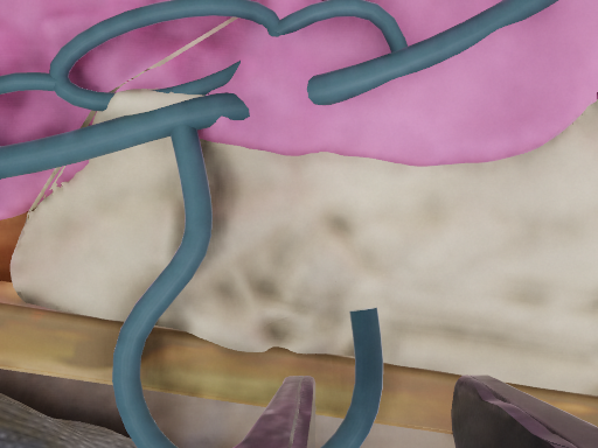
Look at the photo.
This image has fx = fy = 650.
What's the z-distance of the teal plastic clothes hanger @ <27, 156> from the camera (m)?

0.144

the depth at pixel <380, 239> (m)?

0.161

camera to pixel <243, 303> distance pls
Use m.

0.162

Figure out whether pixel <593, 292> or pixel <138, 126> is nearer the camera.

pixel <138, 126>

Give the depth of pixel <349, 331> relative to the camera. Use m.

0.169

